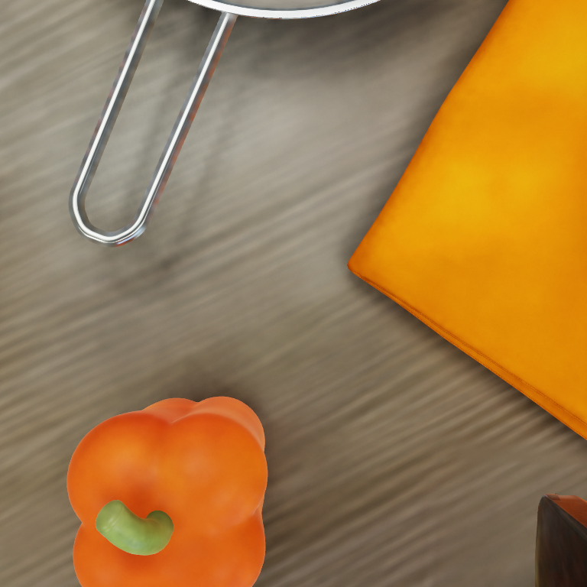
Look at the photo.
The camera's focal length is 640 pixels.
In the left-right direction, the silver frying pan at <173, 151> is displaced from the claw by 2.7cm left.
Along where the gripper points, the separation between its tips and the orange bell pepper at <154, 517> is 2.0cm.
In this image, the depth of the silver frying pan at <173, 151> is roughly 17.0cm.
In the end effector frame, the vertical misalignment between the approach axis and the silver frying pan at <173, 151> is 8.1cm up.
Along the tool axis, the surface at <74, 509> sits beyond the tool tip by 2.7cm.
